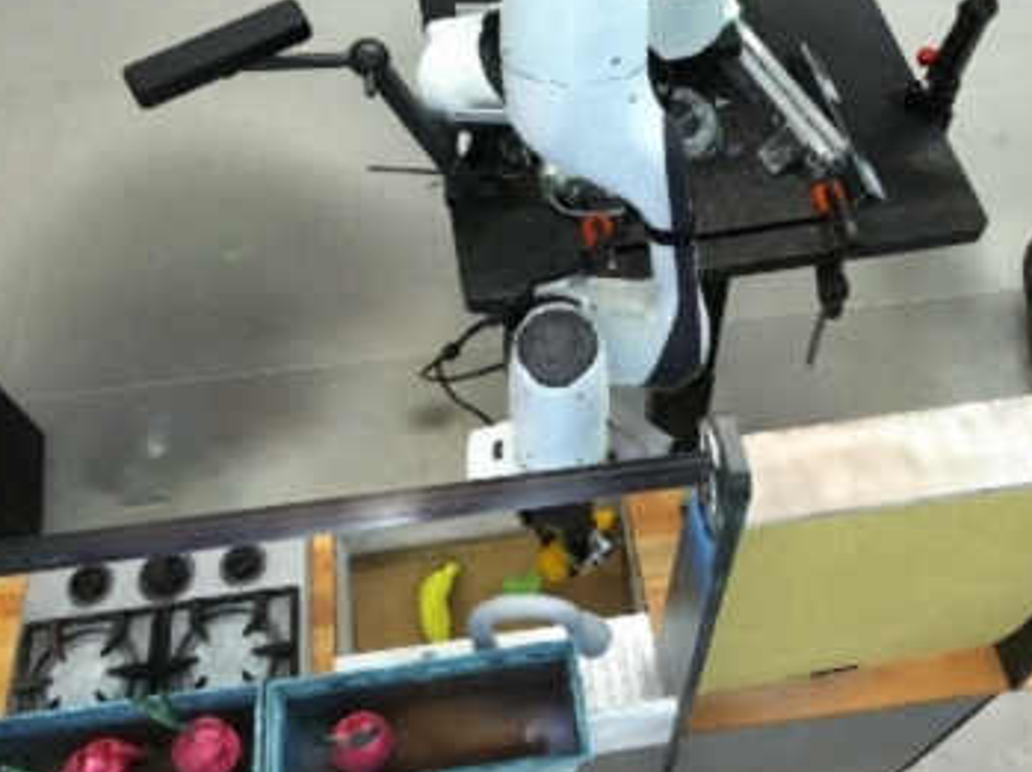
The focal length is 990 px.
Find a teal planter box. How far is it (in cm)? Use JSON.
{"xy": [462, 735], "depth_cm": 85.9}
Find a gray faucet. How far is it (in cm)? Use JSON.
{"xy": [586, 625], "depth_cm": 84.0}
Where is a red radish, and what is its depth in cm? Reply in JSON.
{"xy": [211, 737], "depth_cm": 80.0}
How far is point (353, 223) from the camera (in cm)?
208.5
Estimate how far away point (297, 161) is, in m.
2.19
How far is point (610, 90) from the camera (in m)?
0.71
